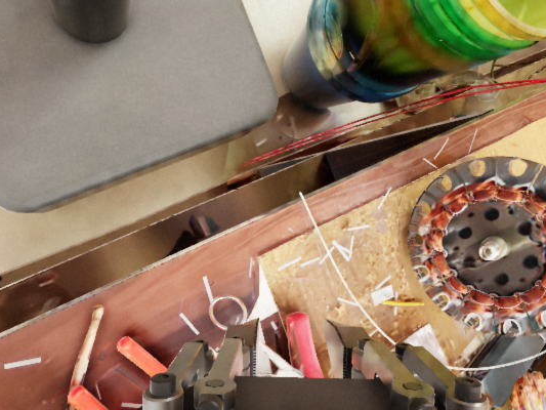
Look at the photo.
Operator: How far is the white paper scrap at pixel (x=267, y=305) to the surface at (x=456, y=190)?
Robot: 168 millimetres
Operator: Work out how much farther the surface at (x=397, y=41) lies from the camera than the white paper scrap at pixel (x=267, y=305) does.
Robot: 384 millimetres
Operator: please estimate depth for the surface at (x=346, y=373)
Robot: 168 millimetres
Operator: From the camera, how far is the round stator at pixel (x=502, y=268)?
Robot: 321 millimetres
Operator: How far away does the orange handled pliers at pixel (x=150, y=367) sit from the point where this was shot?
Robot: 294 millimetres
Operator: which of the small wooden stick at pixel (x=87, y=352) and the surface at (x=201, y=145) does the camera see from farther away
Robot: the surface at (x=201, y=145)
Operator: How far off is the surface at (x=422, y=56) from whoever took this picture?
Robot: 714 millimetres
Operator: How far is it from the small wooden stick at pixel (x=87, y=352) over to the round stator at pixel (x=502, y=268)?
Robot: 294 millimetres
